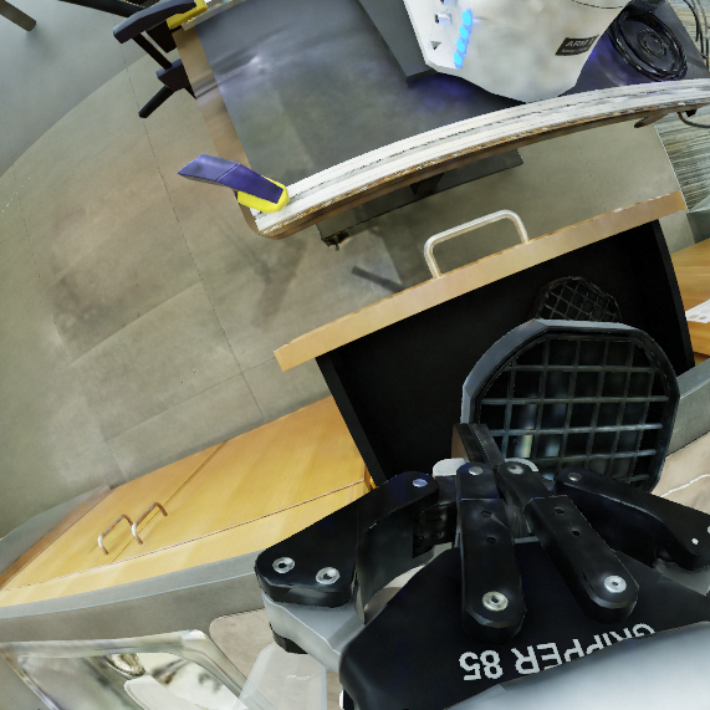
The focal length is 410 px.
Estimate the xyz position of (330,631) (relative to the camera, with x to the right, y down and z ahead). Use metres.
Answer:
(-0.006, 0.054, 0.068)

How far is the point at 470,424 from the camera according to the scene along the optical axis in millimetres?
156

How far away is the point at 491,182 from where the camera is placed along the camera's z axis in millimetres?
1056

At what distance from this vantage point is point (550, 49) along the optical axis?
0.749 ft

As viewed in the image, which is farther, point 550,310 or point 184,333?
point 184,333

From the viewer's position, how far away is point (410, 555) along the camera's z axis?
10.9 cm

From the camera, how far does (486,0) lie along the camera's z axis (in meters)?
0.210

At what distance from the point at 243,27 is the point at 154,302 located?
993 millimetres

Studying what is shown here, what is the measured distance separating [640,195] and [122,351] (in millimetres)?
1737

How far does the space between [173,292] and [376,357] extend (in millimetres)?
953

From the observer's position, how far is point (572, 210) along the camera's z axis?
41.38 inches

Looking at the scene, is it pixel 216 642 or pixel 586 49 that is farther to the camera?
pixel 216 642

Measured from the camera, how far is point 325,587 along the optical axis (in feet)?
0.240

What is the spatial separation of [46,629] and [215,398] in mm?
864

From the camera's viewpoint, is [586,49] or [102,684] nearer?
[586,49]

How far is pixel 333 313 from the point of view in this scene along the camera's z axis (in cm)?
113.8

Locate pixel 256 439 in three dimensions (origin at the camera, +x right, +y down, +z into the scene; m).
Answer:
(-0.230, 0.194, 0.924)

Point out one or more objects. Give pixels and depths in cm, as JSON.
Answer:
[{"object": "cabinet door", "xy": [245, 471], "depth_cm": 70.5}, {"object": "black drip tray grid", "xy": [544, 459], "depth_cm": 16.3}]
